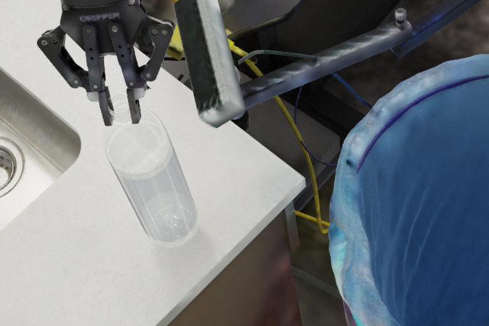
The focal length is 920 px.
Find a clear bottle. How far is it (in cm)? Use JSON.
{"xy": [132, 159], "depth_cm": 97.5}
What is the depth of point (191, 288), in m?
1.182
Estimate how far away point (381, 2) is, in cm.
223.1
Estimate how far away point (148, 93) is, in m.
1.305
